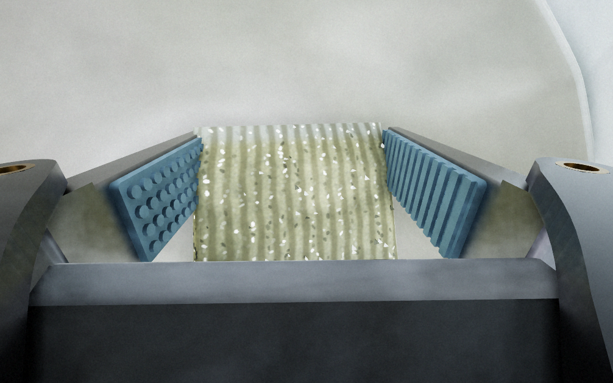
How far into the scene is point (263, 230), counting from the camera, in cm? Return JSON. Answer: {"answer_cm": 8}
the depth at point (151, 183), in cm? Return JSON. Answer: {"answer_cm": 5}
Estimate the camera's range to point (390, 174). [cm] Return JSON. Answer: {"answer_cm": 9}
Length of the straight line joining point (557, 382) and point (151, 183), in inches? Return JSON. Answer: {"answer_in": 3}
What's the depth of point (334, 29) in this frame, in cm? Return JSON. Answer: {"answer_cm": 11}
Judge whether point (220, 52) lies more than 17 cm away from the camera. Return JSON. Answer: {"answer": false}
